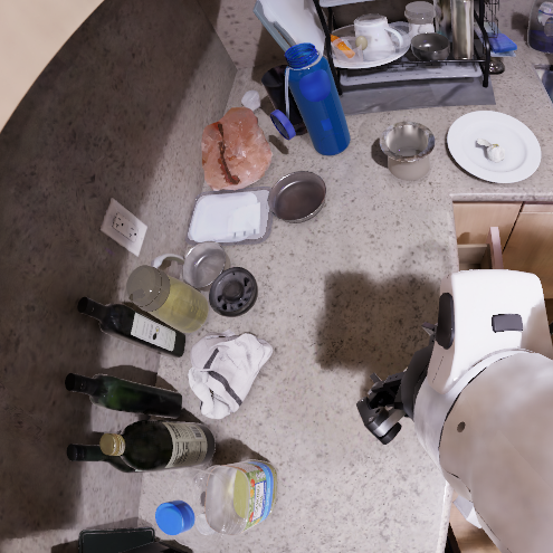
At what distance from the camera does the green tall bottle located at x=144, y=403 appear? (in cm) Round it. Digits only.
59

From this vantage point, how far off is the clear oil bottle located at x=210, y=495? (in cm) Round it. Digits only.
38

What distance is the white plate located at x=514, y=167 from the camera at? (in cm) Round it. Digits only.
63

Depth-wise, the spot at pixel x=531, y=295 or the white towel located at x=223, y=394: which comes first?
spot at pixel x=531, y=295

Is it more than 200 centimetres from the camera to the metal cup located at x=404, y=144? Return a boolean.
False

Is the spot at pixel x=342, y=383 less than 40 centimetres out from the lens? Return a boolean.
False

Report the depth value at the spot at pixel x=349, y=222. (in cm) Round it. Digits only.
73

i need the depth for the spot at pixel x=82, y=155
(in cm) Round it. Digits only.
55

